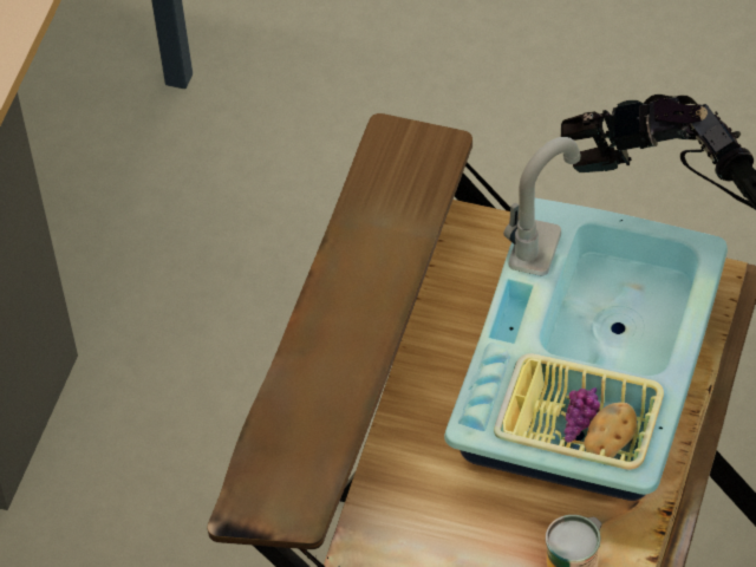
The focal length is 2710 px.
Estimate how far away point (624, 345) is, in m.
3.354
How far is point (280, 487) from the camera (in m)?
3.166
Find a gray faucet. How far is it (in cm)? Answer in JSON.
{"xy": [536, 266], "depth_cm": 334.8}
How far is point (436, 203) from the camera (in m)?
3.409
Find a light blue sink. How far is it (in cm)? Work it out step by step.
Location: (585, 315)
Endpoints: (486, 317), (692, 379)
Size in the image = √((692 − 486)² + (379 − 317)²) = 215 px
Actual size ≈ 26.3 cm
Distance = focal length × actual size / size in the image = 2710 × 26.3 / 215 = 331.5 cm
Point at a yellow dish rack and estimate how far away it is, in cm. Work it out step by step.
Location: (530, 382)
Endpoints: (505, 393), (654, 428)
Size in the image = √((654 − 505)² + (428 − 393)²) = 153 px
Actual size ≈ 18.2 cm
Distance = focal length × actual size / size in the image = 2710 × 18.2 / 153 = 322.4 cm
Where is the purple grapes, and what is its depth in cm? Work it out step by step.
Location: (586, 408)
Endpoints: (566, 413), (595, 416)
Size in the image = √((595 − 566)² + (416 − 413)²) = 29 px
Actual size ≈ 3.5 cm
Distance = focal length × actual size / size in the image = 2710 × 3.5 / 29 = 327.1 cm
